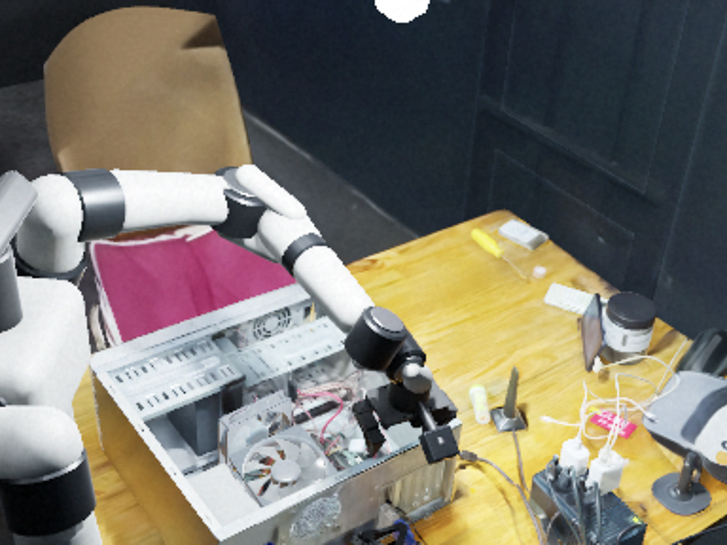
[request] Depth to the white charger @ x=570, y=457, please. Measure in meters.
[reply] approx. 1.60 m
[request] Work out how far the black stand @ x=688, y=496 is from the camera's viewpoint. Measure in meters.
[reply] approx. 1.66 m
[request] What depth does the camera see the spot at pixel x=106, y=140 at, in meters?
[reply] approx. 2.63 m
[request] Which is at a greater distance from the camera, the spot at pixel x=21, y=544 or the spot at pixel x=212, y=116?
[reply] the spot at pixel x=212, y=116
